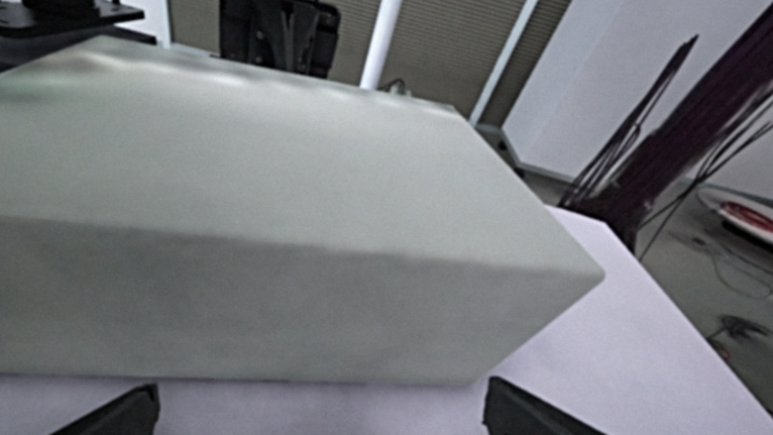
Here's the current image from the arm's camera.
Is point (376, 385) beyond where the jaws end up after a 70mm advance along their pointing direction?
No

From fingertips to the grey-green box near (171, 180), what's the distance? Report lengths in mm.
75mm

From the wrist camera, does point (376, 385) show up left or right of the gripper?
Right

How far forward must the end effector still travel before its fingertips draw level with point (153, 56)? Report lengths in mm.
120mm

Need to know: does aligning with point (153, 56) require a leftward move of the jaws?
Yes

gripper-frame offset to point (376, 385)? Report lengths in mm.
Right: 23mm, then down: 38mm, then forward: 44mm

